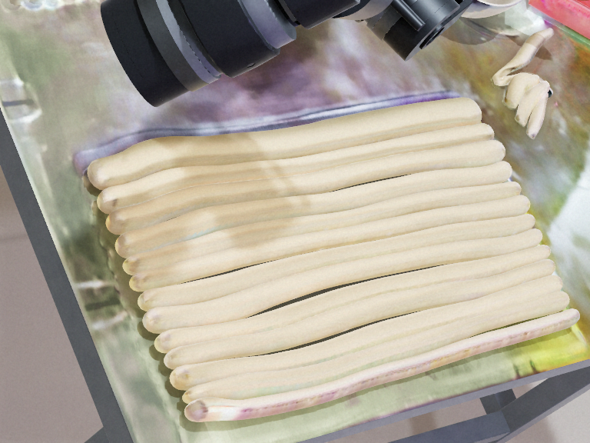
Can you estimate how far the spot at pixel (243,359) is from the cream curved strips at (528,86), in m? Leave out the unit.
Answer:
0.60
Give me the range from the camera to the cream rounded rod at (192,374). Give it in m. Leave out the unit.
Answer:
2.14
How far from the camera would you say the cream curved strips at (528,86) is, in m? Leave out the unit.
Answer:
2.59
Find the distance between the spot at pixel (243,359) and the camera. Give it in m. Leave out the unit.
Answer:
2.18
How far away does the spot at pixel (92,163) sit from the point where this was shot, in m? Leave out the unit.
Answer:
2.20
